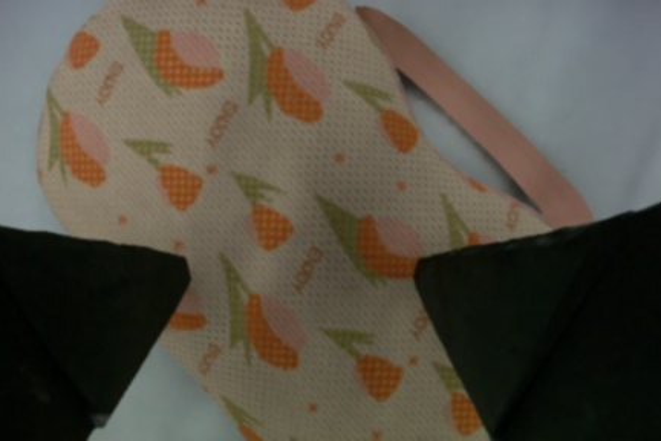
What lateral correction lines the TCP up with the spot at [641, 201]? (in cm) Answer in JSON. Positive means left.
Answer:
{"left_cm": -20.3}
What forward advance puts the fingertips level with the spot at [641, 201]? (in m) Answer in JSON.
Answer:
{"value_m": 0.075}
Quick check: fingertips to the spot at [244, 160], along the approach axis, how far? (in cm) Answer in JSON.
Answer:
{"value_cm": 3.8}
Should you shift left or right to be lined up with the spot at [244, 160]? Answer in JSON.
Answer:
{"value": "left"}
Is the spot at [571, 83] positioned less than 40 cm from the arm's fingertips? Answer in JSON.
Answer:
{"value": true}
